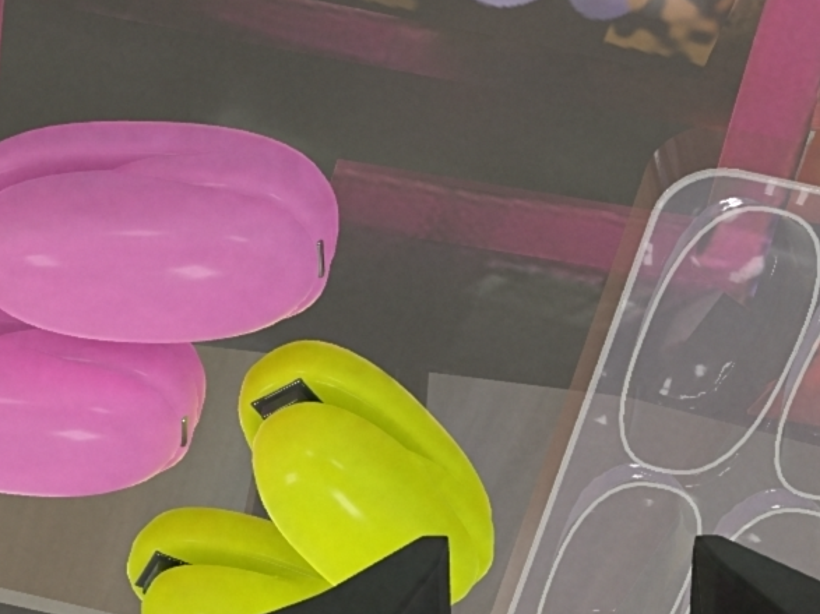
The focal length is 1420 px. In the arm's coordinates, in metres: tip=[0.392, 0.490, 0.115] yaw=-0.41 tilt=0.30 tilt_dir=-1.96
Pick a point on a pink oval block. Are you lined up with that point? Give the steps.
Pink oval block: at (203, 233)
Going straight down, the gripper lands at: (549, 92)
Offset right in the picture ≈ -0.052 m
Offset up in the picture ≈ -0.009 m
Picture right, in the arm's axes = (cos(yaw), sin(yaw)) = (cos(-0.41), sin(-0.41)) = (0.917, -0.399)
Picture up, in the arm's axes = (-sin(yaw), cos(yaw)) = (0.399, 0.917)
Move = offset right * picture right + offset up * picture up = -0.052 * (0.917, -0.399) + (-0.009) * (0.399, 0.917) = (-0.051, 0.012) m
Target = tip + move = (0.392, 0.490) + (-0.051, 0.012) = (0.341, 0.502) m
Length of the move = sqrt((-0.051)^2 + 0.012^2) = 0.052 m
Lined up (within 0.02 m)? 0.052 >= 0.02, so no
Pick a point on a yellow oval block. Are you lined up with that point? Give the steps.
Yellow oval block: at (356, 497)
Going straight down, the gripper lands at: (549, 92)
Offset right in the picture ≈ -0.033 m
Offset up in the picture ≈ -0.061 m
Picture right, in the arm's axes = (cos(yaw), sin(yaw)) = (cos(-0.41), sin(-0.41)) = (0.917, -0.399)
Picture up, in the arm's axes = (-sin(yaw), cos(yaw)) = (0.399, 0.917)
Move = offset right * picture right + offset up * picture up = -0.033 * (0.917, -0.399) + (-0.061) * (0.399, 0.917) = (-0.055, -0.043) m
Target = tip + move = (0.392, 0.490) + (-0.055, -0.043) = (0.337, 0.447) m
Length of the move = sqrt((-0.055)^2 + (-0.043)^2) = 0.070 m
Lined up (within 0.02 m)? 0.070 >= 0.02, so no
